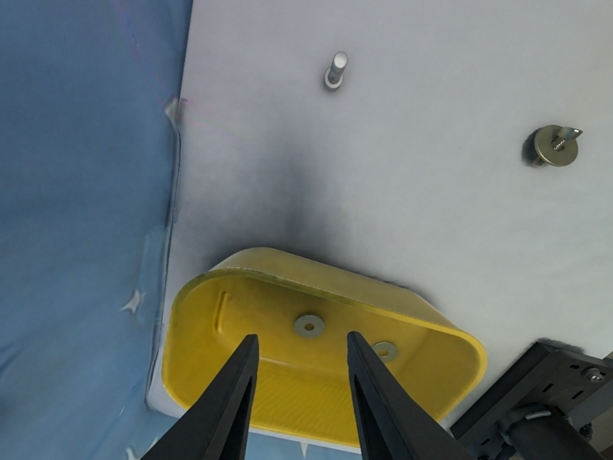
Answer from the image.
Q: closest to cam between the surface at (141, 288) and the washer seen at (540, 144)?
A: The washer seen at (540, 144)
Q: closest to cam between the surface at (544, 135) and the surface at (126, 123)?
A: The surface at (126, 123)
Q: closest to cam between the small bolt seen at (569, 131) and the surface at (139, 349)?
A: The small bolt seen at (569, 131)
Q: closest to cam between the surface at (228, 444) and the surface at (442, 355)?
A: The surface at (228, 444)
